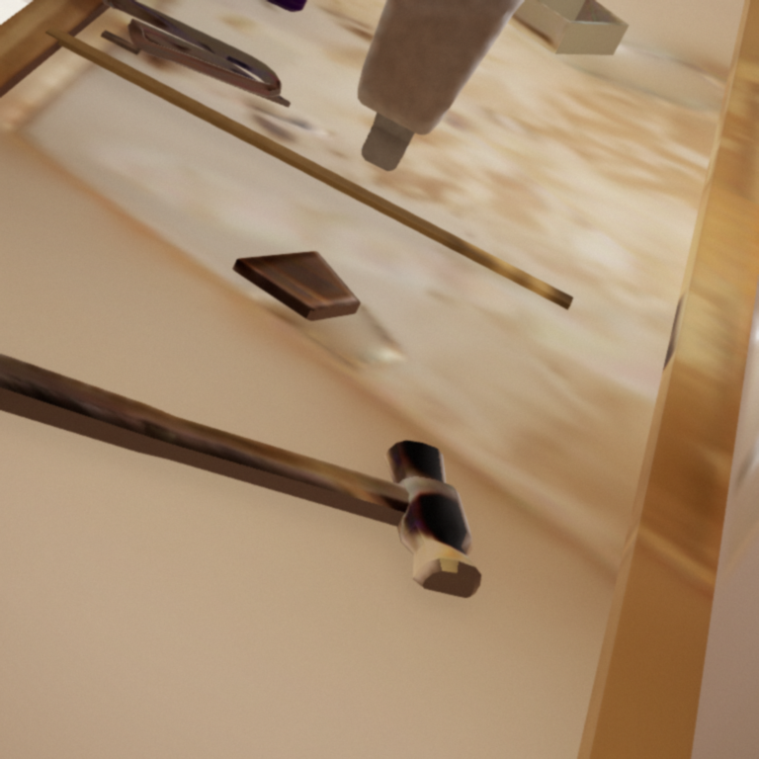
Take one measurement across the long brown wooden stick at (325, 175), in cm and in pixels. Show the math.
Actual size: about 28.0 cm
Opposite edges: (46, 30), (571, 303)
Apparent size = sqrt((571 - 46)^2 + (303 - 30)^2) = 592 px
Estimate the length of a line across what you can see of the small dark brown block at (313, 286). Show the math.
Actual size: about 4.5 cm
Opposite edges: (267, 255), (354, 314)
Apparent size = sqrt((354 - 267)^2 + (314 - 255)^2) = 105 px
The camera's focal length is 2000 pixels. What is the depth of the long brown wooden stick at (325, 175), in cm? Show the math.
Depth = focal length * actual size / apparent size = 2000 * 28.0 / 592 = 94.6 cm
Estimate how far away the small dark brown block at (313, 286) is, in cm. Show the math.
Depth = focal length * actual size / apparent size = 2000 * 4.5 / 105 = 85.7 cm
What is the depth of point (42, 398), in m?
0.695
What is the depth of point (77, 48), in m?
0.944
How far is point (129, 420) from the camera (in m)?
0.705
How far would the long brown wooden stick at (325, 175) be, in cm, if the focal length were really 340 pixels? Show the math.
Depth = focal length * actual size / apparent size = 340 * 28.0 / 592 = 16.1 cm
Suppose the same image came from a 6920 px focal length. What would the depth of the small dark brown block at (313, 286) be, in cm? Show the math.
Depth = focal length * actual size / apparent size = 6920 * 4.5 / 105 = 296.6 cm
